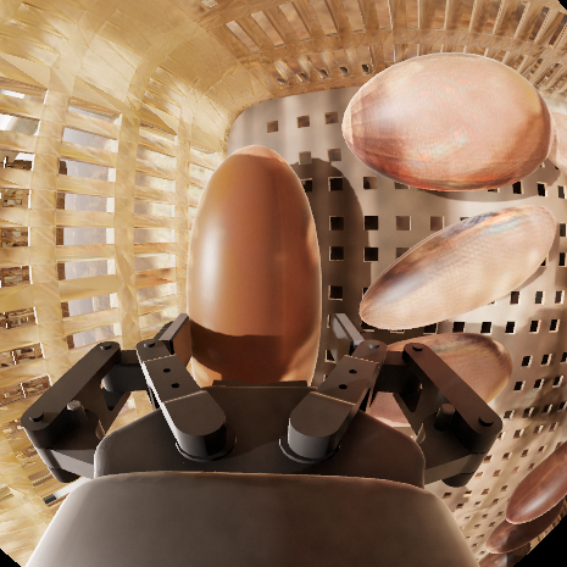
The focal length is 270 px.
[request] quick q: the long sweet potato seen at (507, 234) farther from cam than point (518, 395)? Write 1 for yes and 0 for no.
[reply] 0
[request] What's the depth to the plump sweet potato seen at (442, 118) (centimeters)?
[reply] 7.7 cm
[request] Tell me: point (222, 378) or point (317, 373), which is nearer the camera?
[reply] point (222, 378)
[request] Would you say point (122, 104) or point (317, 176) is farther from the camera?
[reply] point (317, 176)
